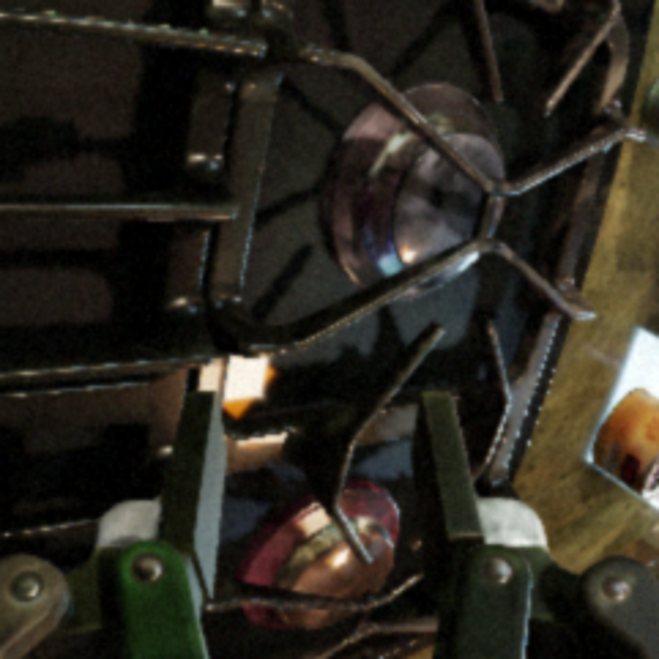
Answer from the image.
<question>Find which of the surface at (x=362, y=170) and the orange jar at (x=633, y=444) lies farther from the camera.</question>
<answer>orange jar at (x=633, y=444)</answer>
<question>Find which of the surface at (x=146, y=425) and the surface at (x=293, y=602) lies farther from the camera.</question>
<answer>surface at (x=293, y=602)</answer>
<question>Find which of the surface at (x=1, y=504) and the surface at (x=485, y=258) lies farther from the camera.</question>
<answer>surface at (x=485, y=258)</answer>
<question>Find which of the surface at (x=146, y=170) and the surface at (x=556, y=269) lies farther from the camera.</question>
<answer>surface at (x=556, y=269)</answer>
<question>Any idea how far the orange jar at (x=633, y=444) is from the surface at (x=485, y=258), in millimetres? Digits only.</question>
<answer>277</answer>
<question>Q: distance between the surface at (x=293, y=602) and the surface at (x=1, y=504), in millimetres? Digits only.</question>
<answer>144</answer>
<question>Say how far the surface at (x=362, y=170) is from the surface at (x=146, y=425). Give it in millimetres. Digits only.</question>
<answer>139</answer>
